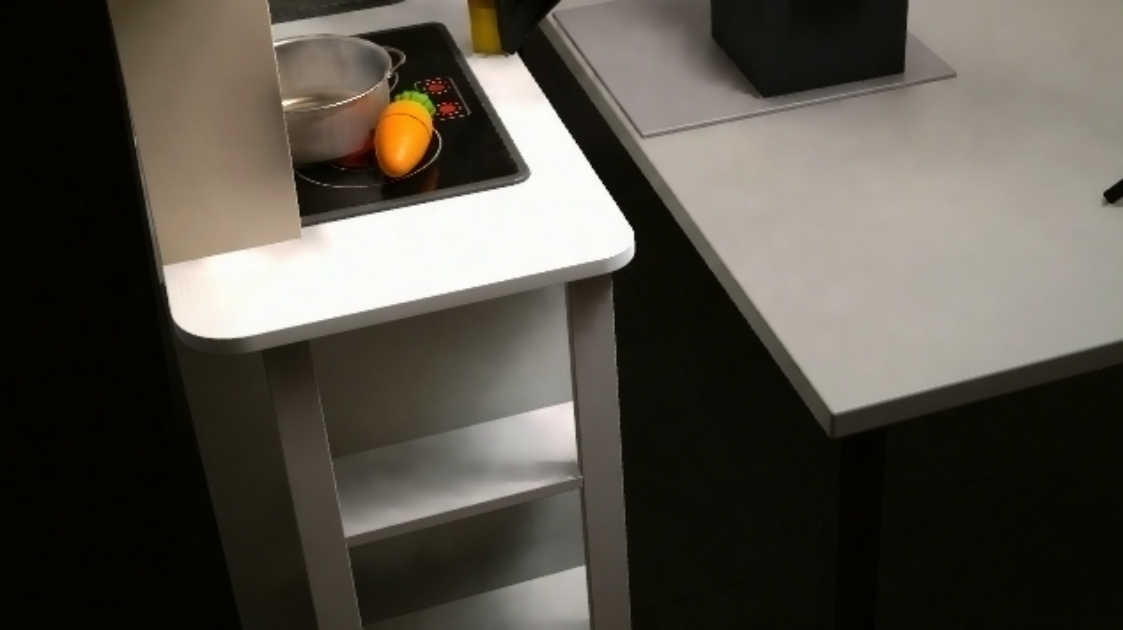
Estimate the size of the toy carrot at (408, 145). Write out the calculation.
Actual size ≈ 3.7 cm
Opposite edges: (375, 145), (428, 145)
Apparent size = 428 − 375 = 53 px
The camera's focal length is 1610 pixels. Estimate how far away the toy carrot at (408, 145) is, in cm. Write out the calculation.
Depth = focal length × actual size / apparent size = 1610 × 3.7 / 53 = 112.4 cm
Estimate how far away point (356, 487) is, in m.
1.136
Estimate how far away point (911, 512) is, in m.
1.640
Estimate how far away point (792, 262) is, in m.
1.250
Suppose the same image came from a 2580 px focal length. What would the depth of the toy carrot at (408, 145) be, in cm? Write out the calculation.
Depth = focal length × actual size / apparent size = 2580 × 3.7 / 53 = 180.1 cm
